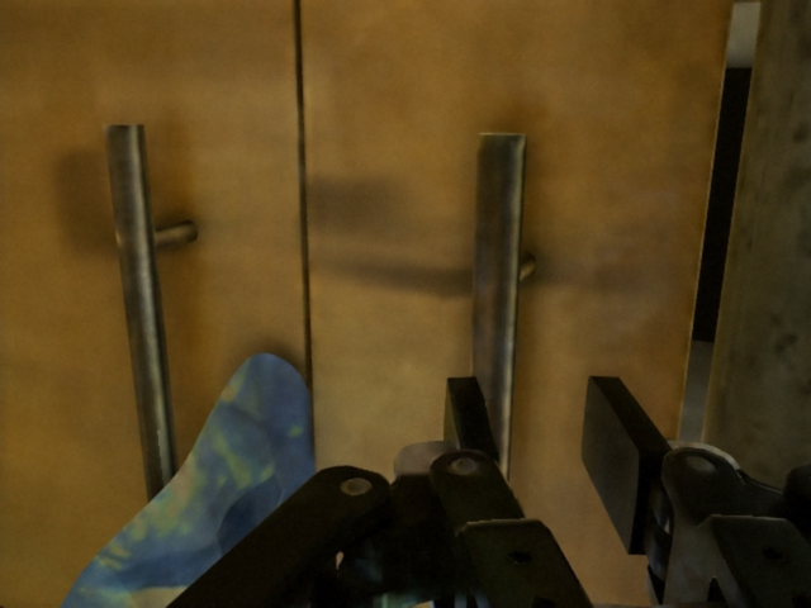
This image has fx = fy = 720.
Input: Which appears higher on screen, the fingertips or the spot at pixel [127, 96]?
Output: the spot at pixel [127, 96]
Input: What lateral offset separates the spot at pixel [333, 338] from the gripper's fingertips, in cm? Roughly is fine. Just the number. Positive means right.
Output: -5
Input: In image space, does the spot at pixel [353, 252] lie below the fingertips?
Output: no
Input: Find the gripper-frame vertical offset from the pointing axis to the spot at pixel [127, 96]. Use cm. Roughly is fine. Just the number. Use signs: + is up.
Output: 7
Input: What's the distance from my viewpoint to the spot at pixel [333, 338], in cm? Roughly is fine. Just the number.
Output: 24
